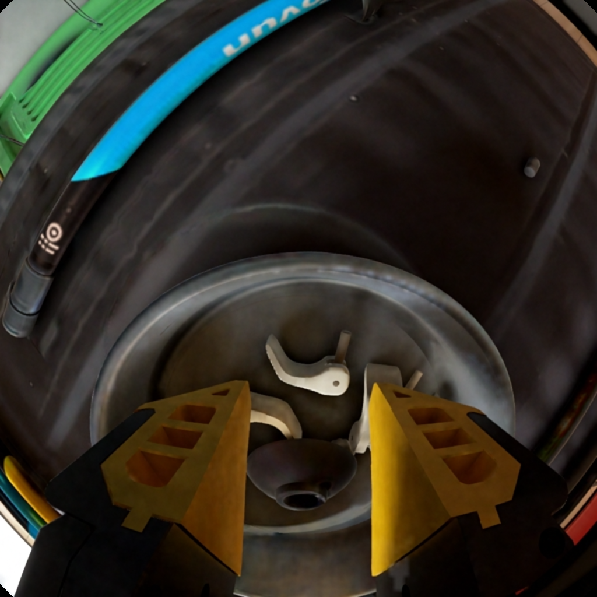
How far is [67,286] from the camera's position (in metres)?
0.114

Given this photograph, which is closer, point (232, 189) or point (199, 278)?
point (199, 278)

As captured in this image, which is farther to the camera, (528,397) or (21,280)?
(528,397)

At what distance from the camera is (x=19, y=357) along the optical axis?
0.381 ft

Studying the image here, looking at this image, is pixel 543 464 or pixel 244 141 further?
pixel 244 141

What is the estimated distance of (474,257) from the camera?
0.367 feet

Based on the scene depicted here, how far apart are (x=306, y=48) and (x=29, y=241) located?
0.189 m

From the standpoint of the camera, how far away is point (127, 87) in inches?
4.25

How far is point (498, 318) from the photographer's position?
0.377ft

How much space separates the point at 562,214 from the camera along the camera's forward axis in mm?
112

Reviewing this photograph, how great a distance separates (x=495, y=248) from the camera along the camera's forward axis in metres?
0.112

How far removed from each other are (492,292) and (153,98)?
175mm

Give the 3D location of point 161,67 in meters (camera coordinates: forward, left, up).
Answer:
(0.107, 0.075, 0.127)

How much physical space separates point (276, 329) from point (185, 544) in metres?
0.086

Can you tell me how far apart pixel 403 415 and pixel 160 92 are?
14.7cm

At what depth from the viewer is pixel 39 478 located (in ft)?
0.404

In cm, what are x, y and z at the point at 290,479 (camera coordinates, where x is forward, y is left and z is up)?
(9.1, 0.3, -6.8)

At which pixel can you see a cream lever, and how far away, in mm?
[333, 369], 98 mm

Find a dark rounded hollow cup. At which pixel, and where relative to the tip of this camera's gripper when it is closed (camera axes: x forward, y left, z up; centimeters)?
[276,463], offset (0.1, 1.3, -3.0)
